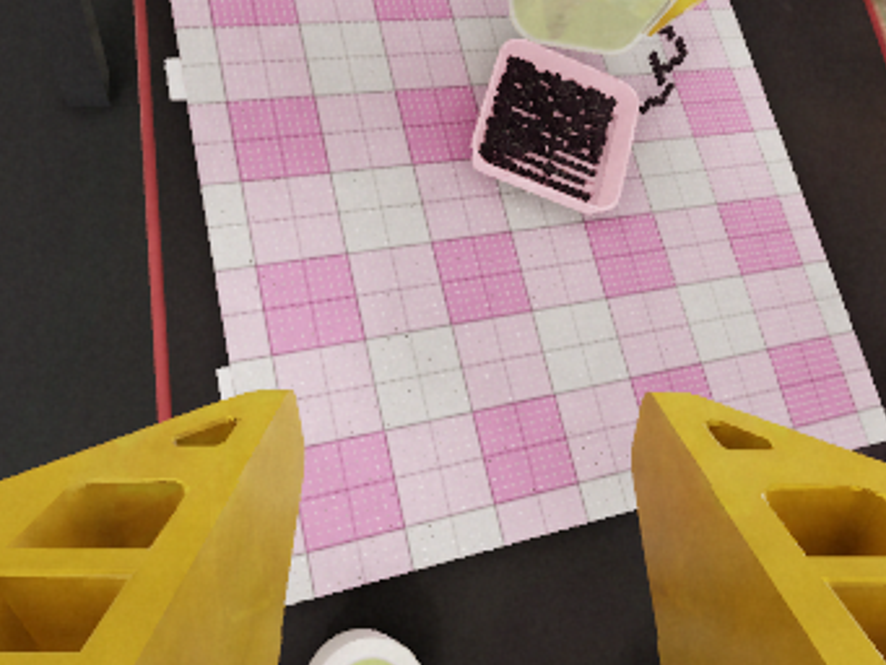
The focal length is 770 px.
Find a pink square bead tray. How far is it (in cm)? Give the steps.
Pixel: (604, 180)
Opposite edges: (486, 98), (628, 155)
Span in pixels = √((628 - 486)² + (155 - 98)²) = 153 px
True span ≈ 5.1 cm
Distance from the camera = focal length · true span / span in pixels = 770 · 5.1 / 153 = 25.7 cm
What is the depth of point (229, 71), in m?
0.240
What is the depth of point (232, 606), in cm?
7.0
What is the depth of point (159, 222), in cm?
22.3
